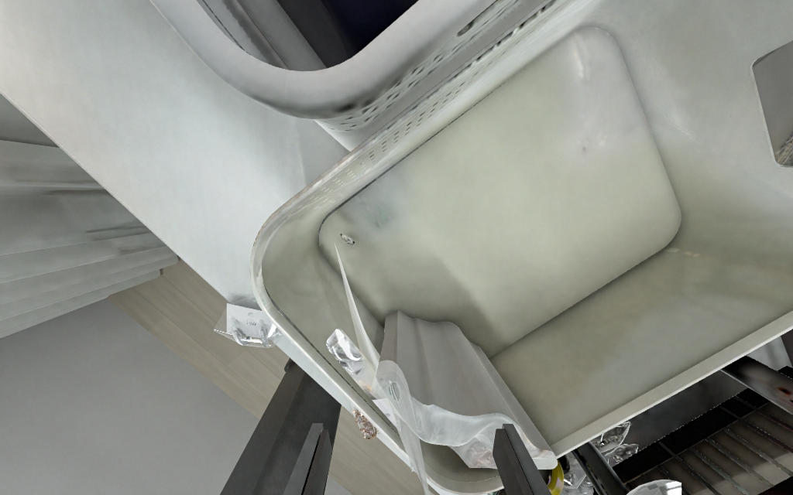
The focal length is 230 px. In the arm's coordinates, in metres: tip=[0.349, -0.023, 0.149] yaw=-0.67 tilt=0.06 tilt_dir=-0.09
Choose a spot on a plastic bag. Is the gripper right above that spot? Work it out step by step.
Plastic bag: at (457, 385)
Spot straight below the gripper: (393, 280)
Gap right in the picture ≈ 0.044 m
Gap up in the picture ≈ -0.049 m
Picture right, in the arm's axes = (cos(yaw), sin(yaw)) = (cos(-0.67), sin(-0.67)) = (0.784, -0.621)
Picture up, in the arm's axes = (-sin(yaw), cos(yaw)) = (0.621, 0.784)
Move = gap right × picture right + gap up × picture up = 0.044 × (0.784, -0.621) + (-0.049) × (0.621, 0.784) = (0.004, -0.066) m
Target = tip + move = (0.349, -0.023) + (0.004, -0.066) = (0.353, -0.089) m
Distance to move = √(0.004² + (-0.066)²) = 0.066 m
Lined up (within 0.02 m)? 0.066 ≥ 0.02, so no
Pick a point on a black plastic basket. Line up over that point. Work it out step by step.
Black plastic basket: at (715, 420)
Spot straight below the gripper: (393, 280)
Gap right in the picture ≈ 0.335 m
Gap up in the picture ≈ -0.136 m
Picture right, in the arm's axes = (cos(yaw), sin(yaw)) = (cos(-0.67), sin(-0.67)) = (0.784, -0.621)
Picture up, in the arm's axes = (-sin(yaw), cos(yaw)) = (0.621, 0.784)
Move = gap right × picture right + gap up × picture up = 0.335 × (0.784, -0.621) + (-0.136) × (0.621, 0.784) = (0.178, -0.315) m
Target = tip + move = (0.349, -0.023) + (0.178, -0.315) = (0.527, -0.338) m
Distance to move = √(0.178² + (-0.315)²) = 0.362 m
Lined up to begin with (within 0.02 m)? 0.362 ≥ 0.02, so no
